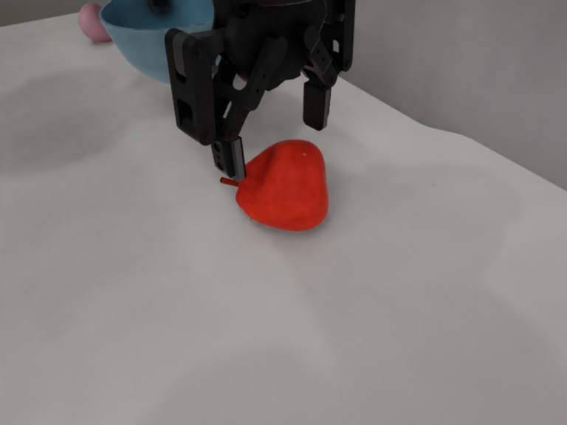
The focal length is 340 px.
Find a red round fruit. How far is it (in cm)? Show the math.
Location: (290, 204)
Opposite edges: (261, 152), (311, 229)
Size in the image = sqrt((311 - 261)**2 + (229 - 152)**2) = 92 px
Actual size ~ 7.9 cm
Depth = focal length * actual size / size in the image = 340 * 7.9 / 92 = 29.2 cm
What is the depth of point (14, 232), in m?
0.322
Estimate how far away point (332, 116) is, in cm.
44.8
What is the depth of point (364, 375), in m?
0.227
